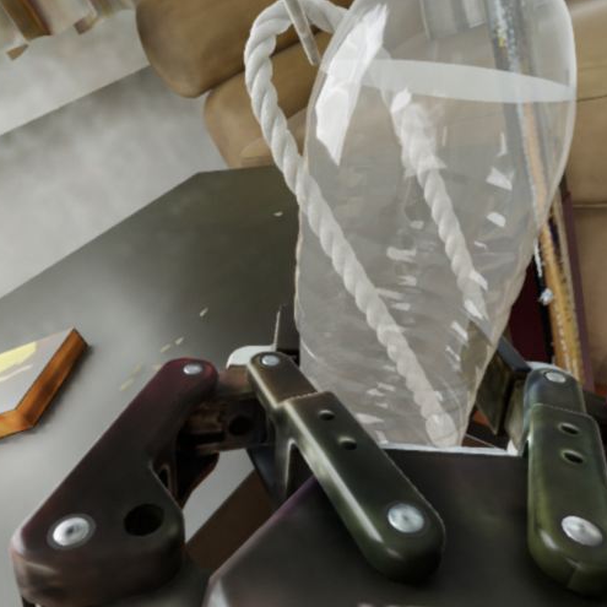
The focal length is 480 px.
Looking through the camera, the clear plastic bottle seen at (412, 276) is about 0.104 m away.
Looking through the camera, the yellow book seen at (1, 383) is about 0.350 m away.
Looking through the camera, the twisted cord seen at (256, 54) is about 0.209 m away.
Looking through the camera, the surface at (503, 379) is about 0.135 m away.
